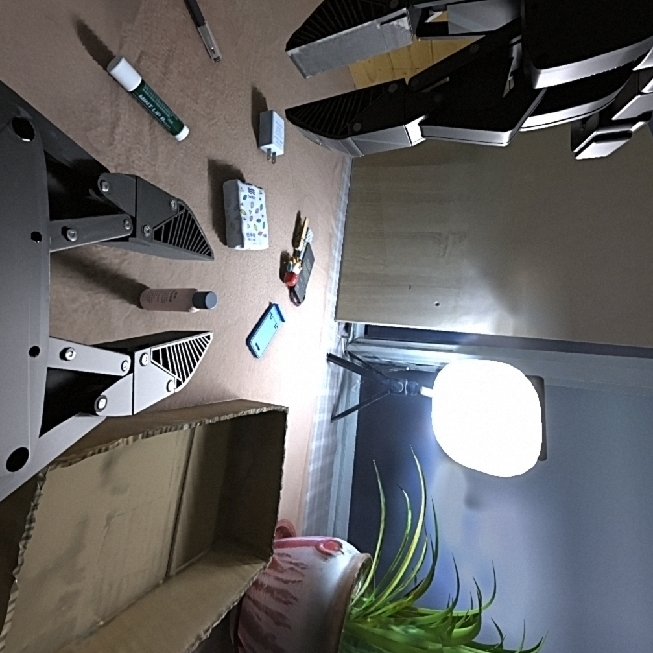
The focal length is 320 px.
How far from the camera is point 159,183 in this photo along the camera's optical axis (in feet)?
0.94

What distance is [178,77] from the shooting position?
11.51 inches

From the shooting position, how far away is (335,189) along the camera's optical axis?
2.232 feet

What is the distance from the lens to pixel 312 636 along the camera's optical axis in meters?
0.37

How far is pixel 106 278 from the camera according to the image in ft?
0.83

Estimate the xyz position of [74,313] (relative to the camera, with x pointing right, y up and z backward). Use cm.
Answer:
(-19.0, 1.2, -23.4)

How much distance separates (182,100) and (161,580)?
0.47m

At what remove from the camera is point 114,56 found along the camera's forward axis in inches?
9.31

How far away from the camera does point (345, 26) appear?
0.15 m

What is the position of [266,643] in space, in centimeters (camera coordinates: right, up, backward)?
(-6.9, -35.1, -39.4)

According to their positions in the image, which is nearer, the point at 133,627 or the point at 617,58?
the point at 617,58

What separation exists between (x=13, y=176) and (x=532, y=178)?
0.86 m

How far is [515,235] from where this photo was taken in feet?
2.19

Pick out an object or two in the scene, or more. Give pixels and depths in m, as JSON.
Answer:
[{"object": "white tissue pack", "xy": [244, 208], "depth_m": 0.364}, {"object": "green lip balm stick", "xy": [135, 89], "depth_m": 0.242}, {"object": "white wall charger", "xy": [275, 133], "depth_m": 0.414}, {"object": "tripod lamp", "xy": [400, 388], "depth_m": 0.657}, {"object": "small pink bottle", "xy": [154, 298], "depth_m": 0.271}, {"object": "potted plant", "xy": [347, 635], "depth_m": 0.409}]

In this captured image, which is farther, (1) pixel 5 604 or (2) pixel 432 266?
(2) pixel 432 266

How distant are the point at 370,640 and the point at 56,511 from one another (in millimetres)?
371

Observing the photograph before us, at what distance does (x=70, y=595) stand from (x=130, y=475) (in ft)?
0.26

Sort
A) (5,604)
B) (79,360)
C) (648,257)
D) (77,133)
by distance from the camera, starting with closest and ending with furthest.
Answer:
1. (79,360)
2. (5,604)
3. (77,133)
4. (648,257)
